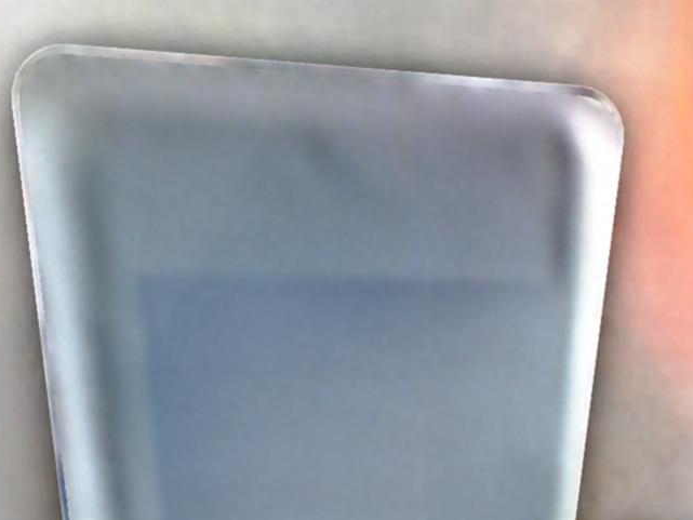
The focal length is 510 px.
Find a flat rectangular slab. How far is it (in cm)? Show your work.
Location: (413, 472)
Edges: (46, 384), (592, 384)
Apparent span = 592 - 46 = 546 px
Physical span ≈ 7.8 cm
Depth = focal length × physical span / apparent span = 510 × 7.8 / 546 = 7.3 cm
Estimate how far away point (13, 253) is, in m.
0.08
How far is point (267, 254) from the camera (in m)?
0.07
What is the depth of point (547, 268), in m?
0.07
